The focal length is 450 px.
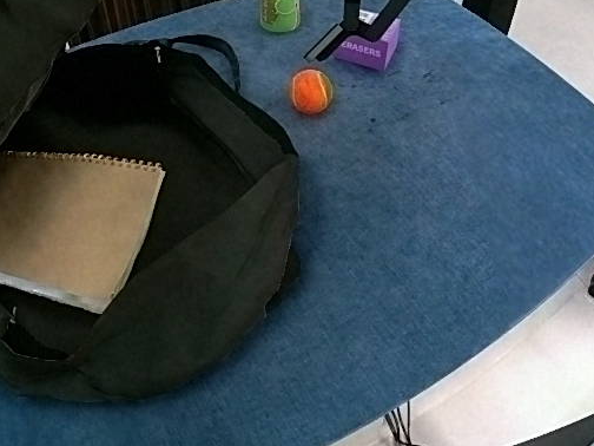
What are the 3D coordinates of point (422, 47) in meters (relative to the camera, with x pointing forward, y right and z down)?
(0.558, 0.171, -0.231)

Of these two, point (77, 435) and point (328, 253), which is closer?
point (77, 435)

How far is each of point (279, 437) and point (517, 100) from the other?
459 mm

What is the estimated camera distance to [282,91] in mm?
500

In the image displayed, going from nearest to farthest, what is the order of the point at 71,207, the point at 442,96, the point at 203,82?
1. the point at 71,207
2. the point at 203,82
3. the point at 442,96

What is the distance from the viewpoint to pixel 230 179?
0.392m

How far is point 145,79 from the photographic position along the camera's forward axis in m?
0.472

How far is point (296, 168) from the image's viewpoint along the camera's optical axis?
1.170 feet

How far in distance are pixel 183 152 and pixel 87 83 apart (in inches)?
7.37

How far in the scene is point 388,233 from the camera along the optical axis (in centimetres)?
39.2

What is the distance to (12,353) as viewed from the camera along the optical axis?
10.97 inches

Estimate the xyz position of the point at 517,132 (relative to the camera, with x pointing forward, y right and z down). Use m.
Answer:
(0.467, 0.254, -0.096)

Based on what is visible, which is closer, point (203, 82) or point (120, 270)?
point (120, 270)

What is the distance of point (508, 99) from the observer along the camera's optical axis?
0.500m

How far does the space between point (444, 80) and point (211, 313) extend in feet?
1.302

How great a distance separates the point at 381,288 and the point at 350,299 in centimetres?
2.7

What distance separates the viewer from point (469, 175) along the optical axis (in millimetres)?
431
